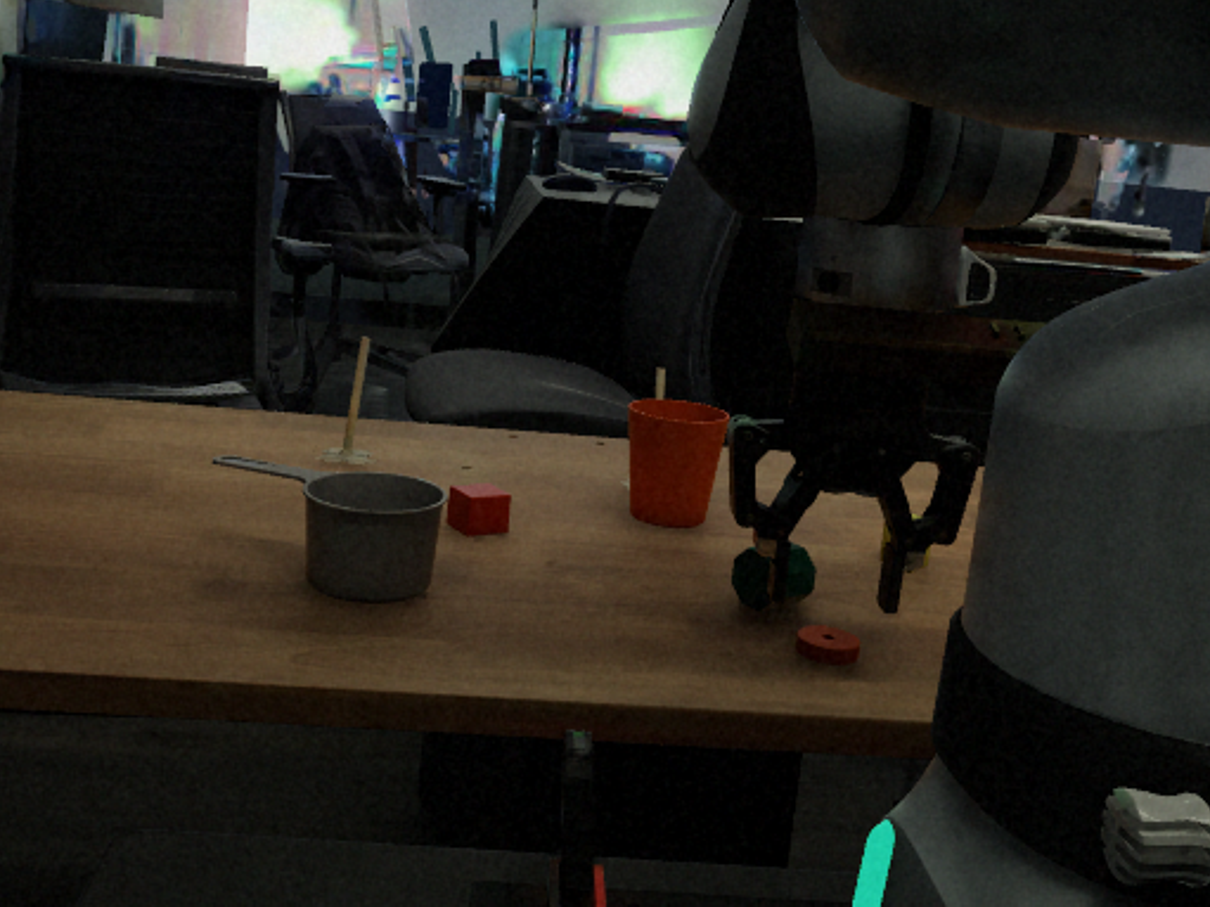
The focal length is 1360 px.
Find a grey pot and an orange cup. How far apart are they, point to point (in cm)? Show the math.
Grey pot: at (363, 541), depth ≈ 78.5 cm
Orange cup: at (664, 434), depth ≈ 99.3 cm
Offset in the image plane ≈ 19.1 cm
Depth offset = 99.3 - 78.5 = 20.8 cm
Straight-line distance = √(offset in the image plane² + depth offset²) = √(19.1² + 20.8²) = 28.2 cm
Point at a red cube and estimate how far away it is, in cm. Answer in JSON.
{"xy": [474, 507], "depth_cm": 94.1}
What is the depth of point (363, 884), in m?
0.55
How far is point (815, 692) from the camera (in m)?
0.74
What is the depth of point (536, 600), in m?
0.83
